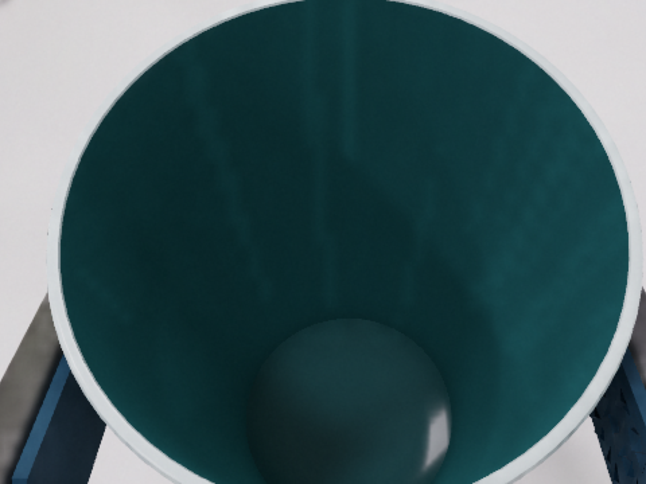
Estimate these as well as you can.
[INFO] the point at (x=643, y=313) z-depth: 13.0 cm
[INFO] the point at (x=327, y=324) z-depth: 23.8 cm
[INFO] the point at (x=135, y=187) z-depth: 14.2 cm
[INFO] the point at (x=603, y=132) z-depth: 12.2 cm
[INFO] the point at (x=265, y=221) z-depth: 18.7 cm
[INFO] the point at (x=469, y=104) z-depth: 14.7 cm
